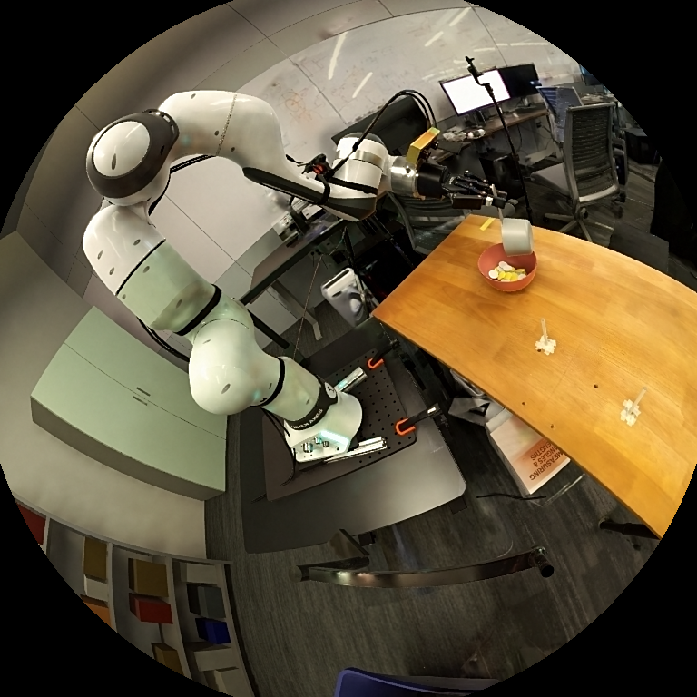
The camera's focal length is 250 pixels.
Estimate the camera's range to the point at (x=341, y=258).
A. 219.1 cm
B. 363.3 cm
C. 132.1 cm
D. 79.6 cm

A

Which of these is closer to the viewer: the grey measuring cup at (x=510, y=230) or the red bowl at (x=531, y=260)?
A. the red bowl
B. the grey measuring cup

B

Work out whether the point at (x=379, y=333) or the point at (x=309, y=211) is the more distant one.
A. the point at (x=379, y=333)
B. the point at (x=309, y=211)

B

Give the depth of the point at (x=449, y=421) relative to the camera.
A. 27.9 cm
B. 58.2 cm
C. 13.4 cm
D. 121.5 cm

D

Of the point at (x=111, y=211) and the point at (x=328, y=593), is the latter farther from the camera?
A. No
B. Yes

B

